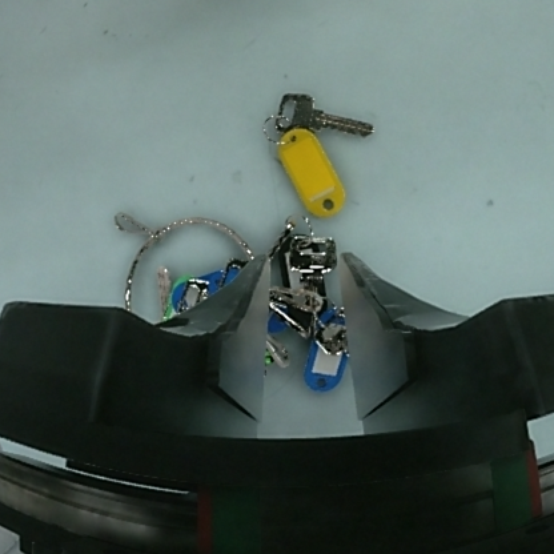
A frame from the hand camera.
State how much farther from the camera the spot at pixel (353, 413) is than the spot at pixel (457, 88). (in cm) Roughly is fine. 5
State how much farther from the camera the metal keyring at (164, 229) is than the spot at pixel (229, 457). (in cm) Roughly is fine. 17
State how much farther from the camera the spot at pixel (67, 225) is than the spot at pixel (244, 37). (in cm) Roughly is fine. 5
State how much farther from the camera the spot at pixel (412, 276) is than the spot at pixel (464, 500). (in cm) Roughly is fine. 15
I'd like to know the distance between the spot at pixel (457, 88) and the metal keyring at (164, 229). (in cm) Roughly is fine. 18
